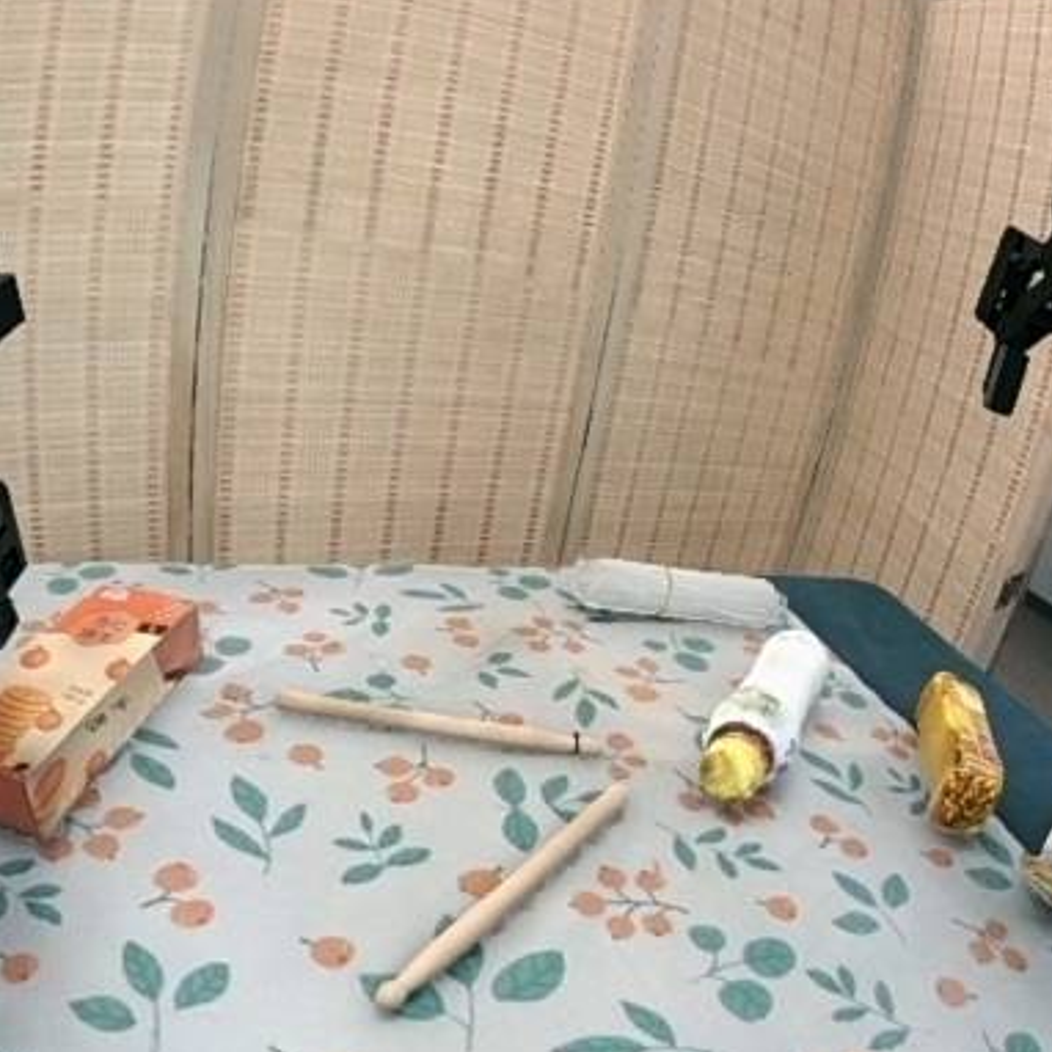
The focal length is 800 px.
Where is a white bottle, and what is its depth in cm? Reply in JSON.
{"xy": [777, 725], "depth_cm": 53.3}
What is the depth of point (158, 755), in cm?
49.8
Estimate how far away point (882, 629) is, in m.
0.877
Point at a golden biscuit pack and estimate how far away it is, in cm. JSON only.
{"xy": [951, 739], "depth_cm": 56.4}
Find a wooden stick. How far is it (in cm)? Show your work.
Location: (381, 714)
Opposite edges: (275, 699), (603, 749)
Size in pixels = sqrt((603 - 275)^2 + (749 - 699)^2) = 332 px
Physical size: about 23.9 cm
Distance = focal length * physical size / size in pixels = 800 * 23.9 / 332 = 57.6 cm
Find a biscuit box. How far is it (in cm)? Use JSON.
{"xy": [75, 717], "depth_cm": 43.6}
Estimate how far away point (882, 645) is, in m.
0.836
